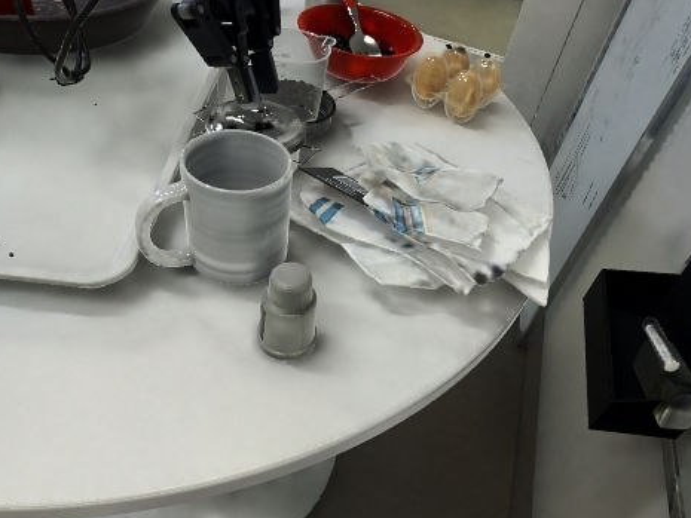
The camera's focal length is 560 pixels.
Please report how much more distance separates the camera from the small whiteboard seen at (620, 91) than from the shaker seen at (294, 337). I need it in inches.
30.8 in
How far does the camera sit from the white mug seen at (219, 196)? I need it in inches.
15.6 in
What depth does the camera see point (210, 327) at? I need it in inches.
16.8 in
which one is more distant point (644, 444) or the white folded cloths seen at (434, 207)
point (644, 444)
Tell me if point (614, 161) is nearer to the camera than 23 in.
no
